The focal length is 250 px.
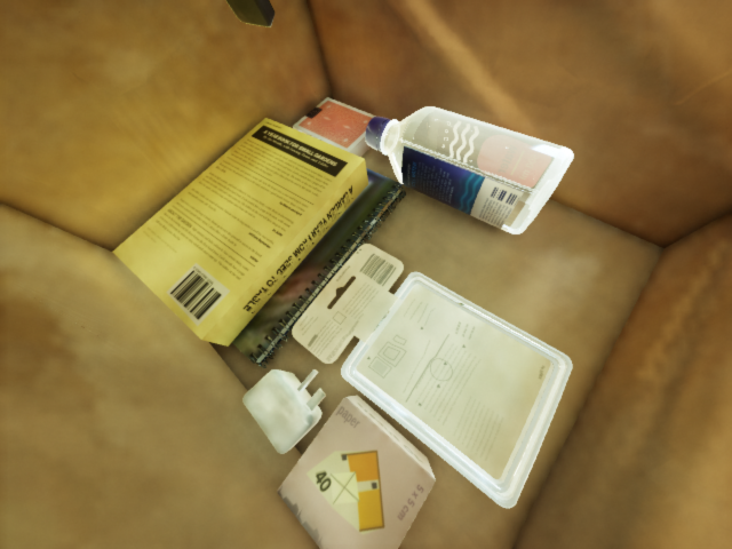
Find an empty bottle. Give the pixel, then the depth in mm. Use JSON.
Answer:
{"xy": [461, 148], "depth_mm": 199}

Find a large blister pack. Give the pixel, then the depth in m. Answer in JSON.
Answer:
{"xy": [456, 349], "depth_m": 0.173}

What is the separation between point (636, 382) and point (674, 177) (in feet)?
0.461

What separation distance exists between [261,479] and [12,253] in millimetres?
189

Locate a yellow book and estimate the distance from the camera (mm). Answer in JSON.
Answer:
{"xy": [237, 213], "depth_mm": 224}

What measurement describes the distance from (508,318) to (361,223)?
0.150m

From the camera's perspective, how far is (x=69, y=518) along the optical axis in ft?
0.227

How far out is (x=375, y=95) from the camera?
0.283 metres

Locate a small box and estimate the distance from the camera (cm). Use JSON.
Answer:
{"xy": [379, 483], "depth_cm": 12.8}

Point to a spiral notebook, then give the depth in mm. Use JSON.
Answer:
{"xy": [327, 261], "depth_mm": 228}

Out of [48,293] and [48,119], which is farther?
[48,119]

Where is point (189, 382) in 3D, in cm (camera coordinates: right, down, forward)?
(-11.4, 7.0, 16.0)

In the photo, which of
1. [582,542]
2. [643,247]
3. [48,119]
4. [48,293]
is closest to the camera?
[582,542]

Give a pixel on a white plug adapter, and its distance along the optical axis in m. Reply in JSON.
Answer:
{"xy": [280, 404], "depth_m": 0.153}

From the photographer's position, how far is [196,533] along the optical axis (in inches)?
3.51

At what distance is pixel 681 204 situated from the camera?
0.576 ft

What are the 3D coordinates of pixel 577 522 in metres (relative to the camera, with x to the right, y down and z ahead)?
(0.103, 0.120, 0.121)

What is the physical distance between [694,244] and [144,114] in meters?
0.426

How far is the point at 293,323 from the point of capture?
0.713ft

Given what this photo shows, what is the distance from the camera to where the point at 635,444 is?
0.121m

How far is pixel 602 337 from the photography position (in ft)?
0.600

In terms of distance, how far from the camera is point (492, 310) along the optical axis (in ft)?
0.661

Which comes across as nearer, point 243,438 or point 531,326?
point 243,438
